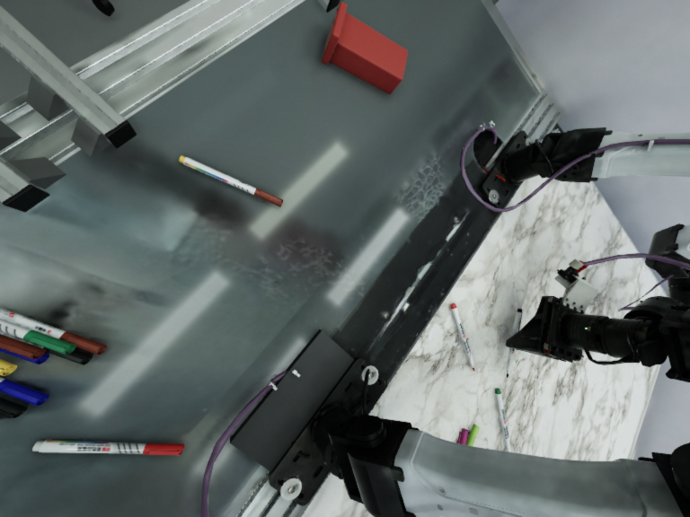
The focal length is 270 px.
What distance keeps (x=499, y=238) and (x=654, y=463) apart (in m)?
0.44

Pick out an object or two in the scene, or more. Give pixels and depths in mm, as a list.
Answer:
- red container (345,34): 428 mm
- marker (9,316): 286 mm
- white pen (463,338): 516 mm

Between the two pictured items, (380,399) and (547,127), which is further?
(547,127)

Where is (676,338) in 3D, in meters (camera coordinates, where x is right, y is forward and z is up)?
(0.418, 0.347, -0.102)

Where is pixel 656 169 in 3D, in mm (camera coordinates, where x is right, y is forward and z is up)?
(482, 425, 138)

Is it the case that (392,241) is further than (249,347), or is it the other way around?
(392,241)

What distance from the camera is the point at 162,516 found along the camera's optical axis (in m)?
0.33

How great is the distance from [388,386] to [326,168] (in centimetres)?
37.6

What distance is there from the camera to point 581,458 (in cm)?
63.1

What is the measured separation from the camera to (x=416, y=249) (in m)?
0.50

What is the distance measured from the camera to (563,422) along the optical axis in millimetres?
617

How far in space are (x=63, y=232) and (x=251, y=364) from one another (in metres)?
0.27

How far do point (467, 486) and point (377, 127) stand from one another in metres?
0.50

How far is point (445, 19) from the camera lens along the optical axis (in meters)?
0.57

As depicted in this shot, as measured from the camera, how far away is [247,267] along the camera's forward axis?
1.275 ft

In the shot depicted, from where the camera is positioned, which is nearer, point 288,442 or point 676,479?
point 676,479

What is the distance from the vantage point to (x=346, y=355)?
0.42 metres

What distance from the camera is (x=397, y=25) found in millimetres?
524
